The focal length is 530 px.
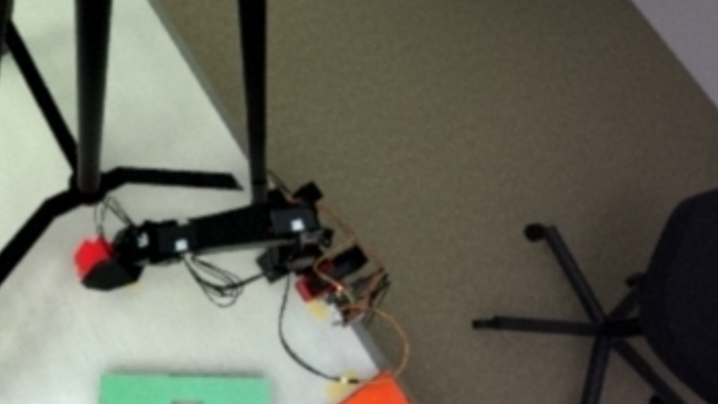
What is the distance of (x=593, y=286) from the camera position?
1878 mm

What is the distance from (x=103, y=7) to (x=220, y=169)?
37.3 centimetres

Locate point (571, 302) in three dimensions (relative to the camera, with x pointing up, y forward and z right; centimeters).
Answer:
(-30.8, 181.3, 58.2)

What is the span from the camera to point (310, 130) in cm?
158.5

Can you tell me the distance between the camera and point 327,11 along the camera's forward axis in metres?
1.771

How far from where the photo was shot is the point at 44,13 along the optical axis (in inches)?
22.29

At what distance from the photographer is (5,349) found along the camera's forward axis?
0.432m

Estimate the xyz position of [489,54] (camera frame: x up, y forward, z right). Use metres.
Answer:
(0.496, 2.033, 0.389)

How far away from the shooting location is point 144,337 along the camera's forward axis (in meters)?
0.503

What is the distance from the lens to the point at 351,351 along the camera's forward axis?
61.4 cm

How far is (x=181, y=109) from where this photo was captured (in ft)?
2.007

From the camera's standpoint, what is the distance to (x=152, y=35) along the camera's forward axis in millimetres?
627

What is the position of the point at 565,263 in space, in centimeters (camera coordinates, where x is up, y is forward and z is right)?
(-18.2, 171.7, 53.3)
